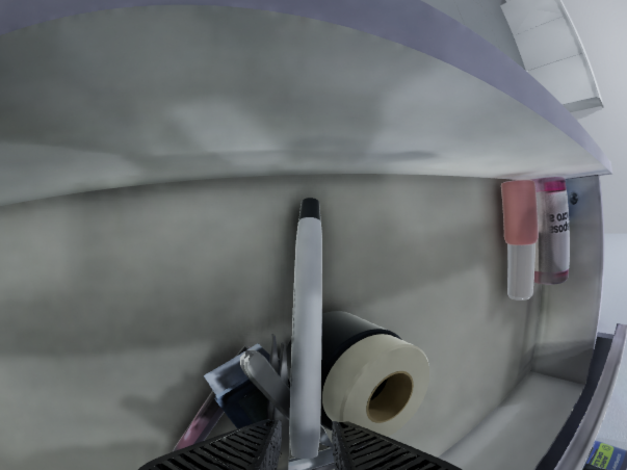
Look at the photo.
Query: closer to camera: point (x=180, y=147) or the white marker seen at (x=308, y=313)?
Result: point (x=180, y=147)
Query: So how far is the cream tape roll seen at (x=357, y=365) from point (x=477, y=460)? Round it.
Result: about 9 in
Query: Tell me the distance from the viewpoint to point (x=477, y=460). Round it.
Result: about 7 in
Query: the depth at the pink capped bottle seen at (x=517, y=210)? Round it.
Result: about 8 in
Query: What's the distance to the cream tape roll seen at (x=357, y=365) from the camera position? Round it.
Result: about 4 in
